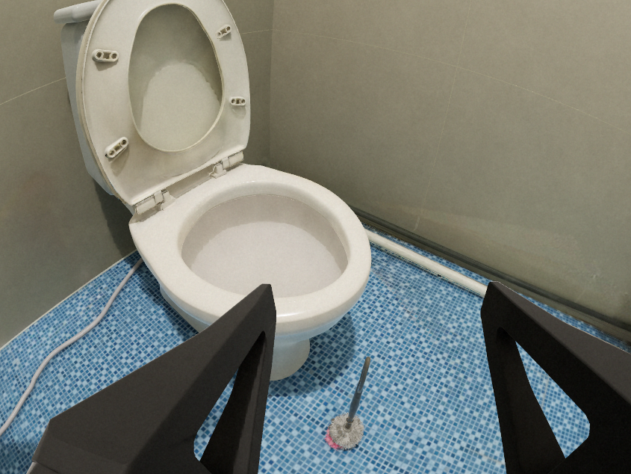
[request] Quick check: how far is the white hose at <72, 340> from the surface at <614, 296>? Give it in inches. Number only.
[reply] 65
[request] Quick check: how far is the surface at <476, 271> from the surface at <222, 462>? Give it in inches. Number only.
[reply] 45
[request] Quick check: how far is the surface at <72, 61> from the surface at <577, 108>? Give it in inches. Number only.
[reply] 46
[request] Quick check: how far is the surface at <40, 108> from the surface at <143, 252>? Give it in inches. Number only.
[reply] 20
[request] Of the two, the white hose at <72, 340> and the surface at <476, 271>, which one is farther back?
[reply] surface at <476, 271>
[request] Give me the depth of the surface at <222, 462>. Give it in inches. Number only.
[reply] 3
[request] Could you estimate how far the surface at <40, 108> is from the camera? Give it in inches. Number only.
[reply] 25
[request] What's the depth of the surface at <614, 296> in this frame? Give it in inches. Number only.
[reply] 33
